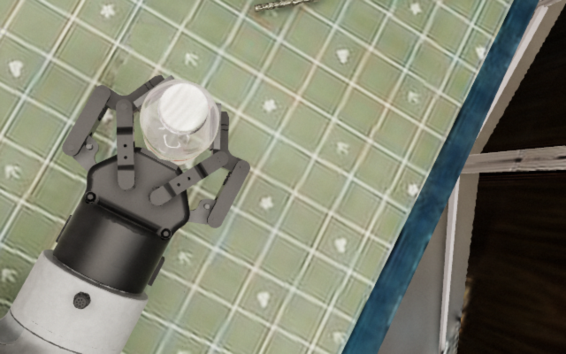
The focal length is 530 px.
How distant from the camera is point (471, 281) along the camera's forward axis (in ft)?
4.32

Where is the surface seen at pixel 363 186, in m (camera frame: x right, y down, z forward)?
(0.094, 0.011, 0.624)

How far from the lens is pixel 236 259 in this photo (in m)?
0.59

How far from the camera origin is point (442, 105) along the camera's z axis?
649 mm

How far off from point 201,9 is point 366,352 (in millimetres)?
432

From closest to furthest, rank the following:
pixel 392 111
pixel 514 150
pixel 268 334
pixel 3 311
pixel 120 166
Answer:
pixel 120 166, pixel 3 311, pixel 268 334, pixel 392 111, pixel 514 150

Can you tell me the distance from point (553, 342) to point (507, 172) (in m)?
0.37

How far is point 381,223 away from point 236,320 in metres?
0.20

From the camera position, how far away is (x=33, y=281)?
381mm

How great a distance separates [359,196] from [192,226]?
0.20 metres

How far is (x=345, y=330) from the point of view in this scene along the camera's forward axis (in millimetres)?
615

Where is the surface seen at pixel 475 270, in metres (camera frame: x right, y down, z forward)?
(0.469, 0.228, 1.304)

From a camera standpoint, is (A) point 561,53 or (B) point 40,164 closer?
(B) point 40,164

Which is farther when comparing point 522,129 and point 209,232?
point 522,129

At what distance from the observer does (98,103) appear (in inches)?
15.95

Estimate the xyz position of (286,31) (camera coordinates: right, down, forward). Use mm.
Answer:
(4, -165, 607)

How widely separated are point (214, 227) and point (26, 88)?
274mm

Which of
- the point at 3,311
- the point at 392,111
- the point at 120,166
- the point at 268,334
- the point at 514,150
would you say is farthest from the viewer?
the point at 514,150

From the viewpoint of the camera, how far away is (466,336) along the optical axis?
1322 millimetres

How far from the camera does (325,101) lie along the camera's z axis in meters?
0.62

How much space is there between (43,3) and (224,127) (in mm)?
271

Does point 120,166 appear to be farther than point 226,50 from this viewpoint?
No

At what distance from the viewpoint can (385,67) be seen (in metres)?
0.63
